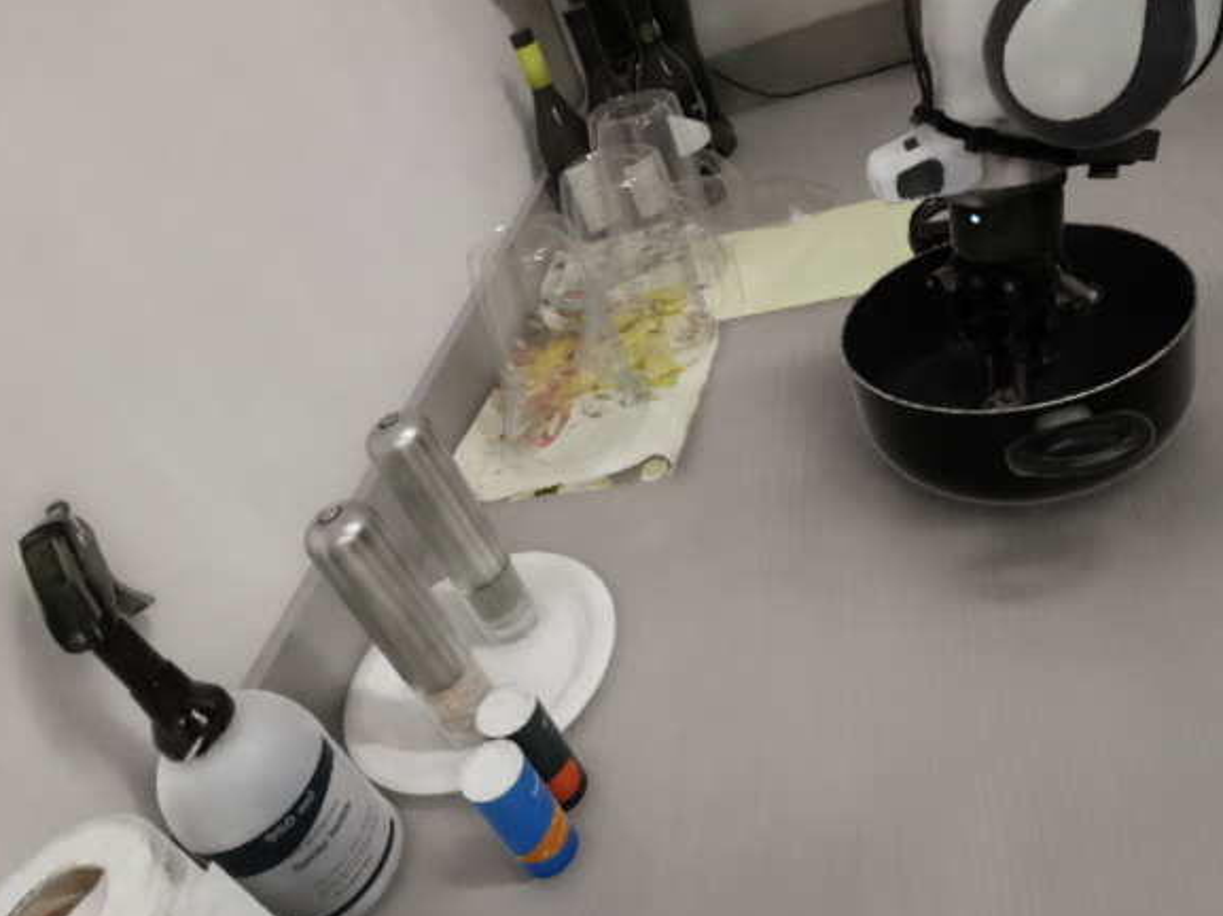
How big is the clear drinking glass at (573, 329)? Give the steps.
True size ~ 23.2 cm
Endpoints: (553, 214), (596, 459)
Size in the image = sqrt((596 - 553)**2 + (459 - 214)**2) = 249 px
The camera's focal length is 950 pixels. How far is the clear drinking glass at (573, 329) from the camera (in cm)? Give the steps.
Depth = focal length * true size / size in the image = 950 * 23.2 / 249 = 88.5 cm
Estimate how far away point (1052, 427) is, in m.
0.584
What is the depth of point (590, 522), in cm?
84.5
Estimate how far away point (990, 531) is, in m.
0.674
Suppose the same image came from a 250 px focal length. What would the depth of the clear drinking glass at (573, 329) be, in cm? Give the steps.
Depth = focal length * true size / size in the image = 250 * 23.2 / 249 = 23.3 cm
